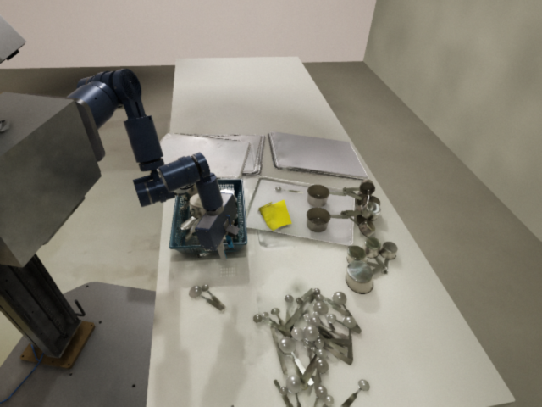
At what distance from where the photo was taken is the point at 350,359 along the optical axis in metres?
0.910

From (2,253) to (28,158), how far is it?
178mm

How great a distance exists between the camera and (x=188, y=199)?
1278 millimetres

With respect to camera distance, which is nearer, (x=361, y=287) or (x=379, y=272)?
(x=361, y=287)

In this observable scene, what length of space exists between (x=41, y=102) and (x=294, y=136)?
3.838 feet

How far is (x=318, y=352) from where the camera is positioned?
91.1 cm

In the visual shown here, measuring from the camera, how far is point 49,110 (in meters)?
0.688

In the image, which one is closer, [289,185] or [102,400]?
[102,400]

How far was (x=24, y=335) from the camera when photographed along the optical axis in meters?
1.160

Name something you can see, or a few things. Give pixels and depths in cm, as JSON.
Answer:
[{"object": "silver tray", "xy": [329, 149], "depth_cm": 164.2}, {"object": "measuring spoon", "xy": [194, 294], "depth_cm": 103.4}]

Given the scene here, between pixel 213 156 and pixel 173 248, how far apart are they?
580 mm

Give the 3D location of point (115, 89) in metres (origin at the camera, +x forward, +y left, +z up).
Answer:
(0.931, 0.423, 0.310)

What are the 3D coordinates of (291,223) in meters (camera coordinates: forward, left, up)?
(1.282, -0.078, -0.075)

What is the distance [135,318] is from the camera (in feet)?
4.396

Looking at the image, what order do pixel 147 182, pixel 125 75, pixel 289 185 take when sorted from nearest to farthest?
1. pixel 125 75
2. pixel 147 182
3. pixel 289 185

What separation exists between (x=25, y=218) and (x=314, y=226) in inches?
33.79

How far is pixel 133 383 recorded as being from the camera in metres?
1.165

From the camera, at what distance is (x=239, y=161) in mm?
1517
